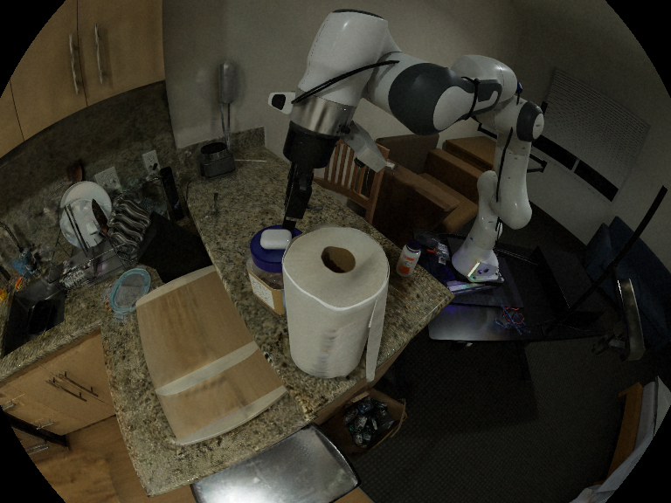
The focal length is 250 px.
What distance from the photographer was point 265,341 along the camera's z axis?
1.677 feet

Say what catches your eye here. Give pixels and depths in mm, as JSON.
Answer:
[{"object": "dish rack", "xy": [113, 261], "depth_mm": 737}, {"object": "wooden chair", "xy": [369, 207], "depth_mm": 1354}, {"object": "white paper towel roll", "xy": [326, 259], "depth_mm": 349}]

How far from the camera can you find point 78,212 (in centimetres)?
65.0

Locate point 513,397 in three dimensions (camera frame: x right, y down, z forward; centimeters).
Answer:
(121.0, 99.6, 122.8)

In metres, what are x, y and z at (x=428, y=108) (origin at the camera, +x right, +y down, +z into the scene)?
(0.107, -0.164, 0.246)

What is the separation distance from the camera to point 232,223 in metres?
0.776

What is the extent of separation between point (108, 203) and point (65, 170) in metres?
0.302

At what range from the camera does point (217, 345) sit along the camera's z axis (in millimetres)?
576

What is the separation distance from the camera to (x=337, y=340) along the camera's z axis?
335 mm

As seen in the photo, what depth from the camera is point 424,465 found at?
97.1cm

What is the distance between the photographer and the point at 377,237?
0.789 meters

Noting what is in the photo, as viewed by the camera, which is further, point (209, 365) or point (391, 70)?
point (209, 365)

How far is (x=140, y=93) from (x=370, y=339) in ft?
4.008

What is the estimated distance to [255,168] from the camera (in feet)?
3.456

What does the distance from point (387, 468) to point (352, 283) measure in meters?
1.316

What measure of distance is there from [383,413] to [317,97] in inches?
44.47

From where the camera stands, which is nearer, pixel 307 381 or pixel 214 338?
pixel 307 381

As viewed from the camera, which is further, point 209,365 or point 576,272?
point 576,272
